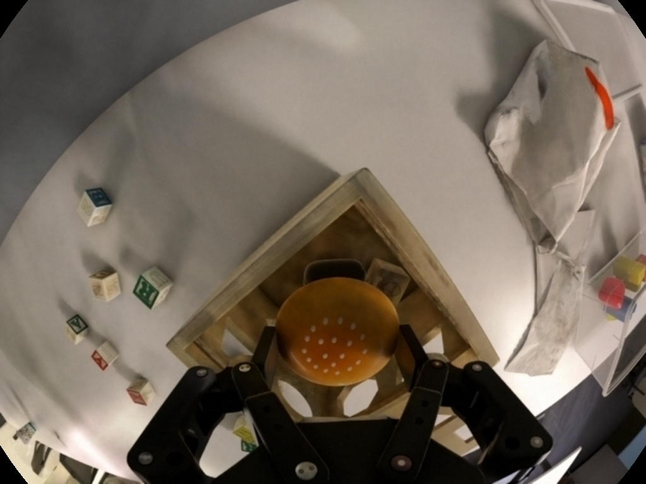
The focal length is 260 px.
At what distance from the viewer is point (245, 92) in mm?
220

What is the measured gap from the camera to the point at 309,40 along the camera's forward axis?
0.679 ft

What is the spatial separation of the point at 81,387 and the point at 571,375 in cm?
101.9

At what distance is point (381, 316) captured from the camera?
0.13 m

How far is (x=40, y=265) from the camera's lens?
0.26 metres

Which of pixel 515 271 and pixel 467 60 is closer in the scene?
pixel 467 60

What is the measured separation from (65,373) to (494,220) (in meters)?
0.81

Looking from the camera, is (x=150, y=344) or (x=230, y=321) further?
(x=150, y=344)

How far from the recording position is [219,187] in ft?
0.79

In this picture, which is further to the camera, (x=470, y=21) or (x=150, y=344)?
(x=150, y=344)

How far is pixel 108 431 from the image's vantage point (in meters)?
0.36

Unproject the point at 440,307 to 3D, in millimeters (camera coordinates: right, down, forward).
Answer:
(85, 48, 174)

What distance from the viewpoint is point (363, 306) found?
0.13m

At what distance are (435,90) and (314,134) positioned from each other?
0.13 meters

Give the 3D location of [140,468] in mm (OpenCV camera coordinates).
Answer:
(-54, 67, 43)

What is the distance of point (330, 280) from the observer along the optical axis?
13.7 centimetres

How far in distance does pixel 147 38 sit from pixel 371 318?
0.977 feet
